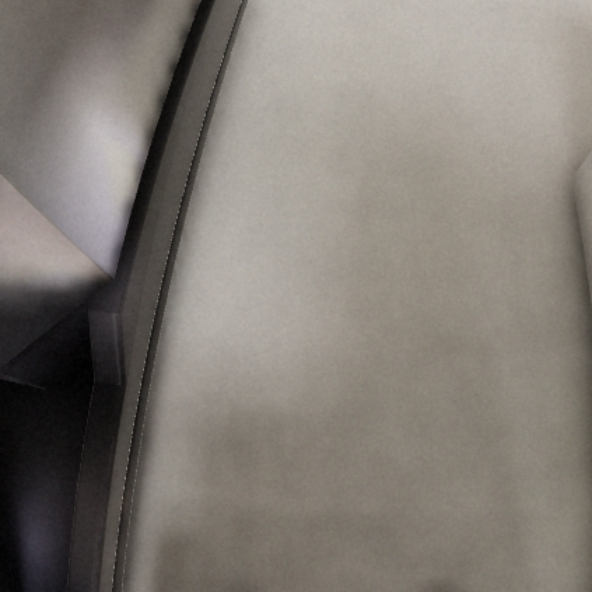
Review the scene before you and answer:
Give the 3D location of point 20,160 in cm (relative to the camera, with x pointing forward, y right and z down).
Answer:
(10.5, -6.3, -3.0)

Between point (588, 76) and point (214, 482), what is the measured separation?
26.0 cm

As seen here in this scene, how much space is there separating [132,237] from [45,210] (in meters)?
0.048

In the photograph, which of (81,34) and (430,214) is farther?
(430,214)

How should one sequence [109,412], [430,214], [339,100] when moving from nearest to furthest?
1. [109,412]
2. [430,214]
3. [339,100]

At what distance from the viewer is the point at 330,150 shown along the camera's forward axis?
0.729 ft

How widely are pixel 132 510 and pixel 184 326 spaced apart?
0.074 metres

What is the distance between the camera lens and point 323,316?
0.199 meters

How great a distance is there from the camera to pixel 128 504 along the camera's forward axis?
17.5 cm

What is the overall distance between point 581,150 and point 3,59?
23.0 centimetres

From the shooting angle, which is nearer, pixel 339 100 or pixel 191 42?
pixel 191 42

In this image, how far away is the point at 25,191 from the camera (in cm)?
10.9

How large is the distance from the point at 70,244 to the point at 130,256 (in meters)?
0.032

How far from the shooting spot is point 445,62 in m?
0.234

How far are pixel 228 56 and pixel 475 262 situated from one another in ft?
0.502

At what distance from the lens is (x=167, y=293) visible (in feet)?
0.663

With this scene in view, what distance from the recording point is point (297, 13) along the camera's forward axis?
0.830 feet

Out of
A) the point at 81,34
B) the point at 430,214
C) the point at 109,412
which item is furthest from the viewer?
the point at 430,214

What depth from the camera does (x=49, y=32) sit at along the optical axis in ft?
0.346

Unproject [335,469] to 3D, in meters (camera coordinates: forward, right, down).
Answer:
(0.180, 0.013, 0.062)

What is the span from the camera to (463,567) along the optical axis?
164 mm

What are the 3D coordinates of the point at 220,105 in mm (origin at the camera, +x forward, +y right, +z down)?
(236, -37, -89)

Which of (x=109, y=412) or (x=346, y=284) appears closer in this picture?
(x=109, y=412)
